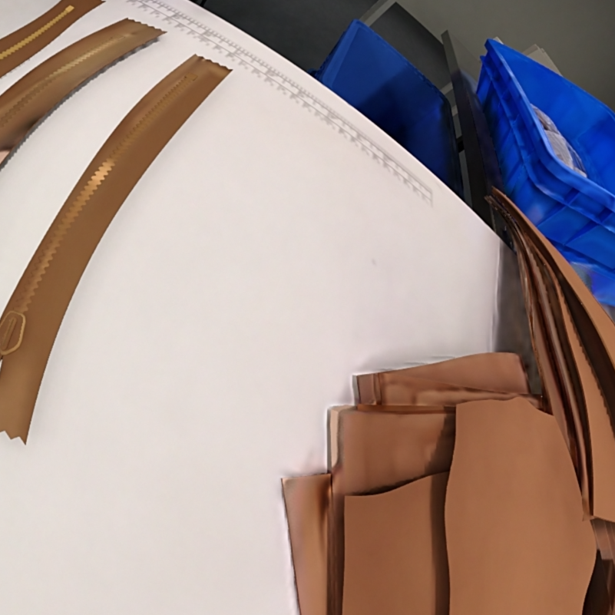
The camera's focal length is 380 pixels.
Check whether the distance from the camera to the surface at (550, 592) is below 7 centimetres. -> No
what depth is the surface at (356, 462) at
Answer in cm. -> Around 14.1 centimetres
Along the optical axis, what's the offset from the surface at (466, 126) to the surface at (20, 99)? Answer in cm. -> Around -50.3 centimetres
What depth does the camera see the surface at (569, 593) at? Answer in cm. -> Around 11.4 centimetres
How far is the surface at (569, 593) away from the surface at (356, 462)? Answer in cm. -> Around 13.2 centimetres
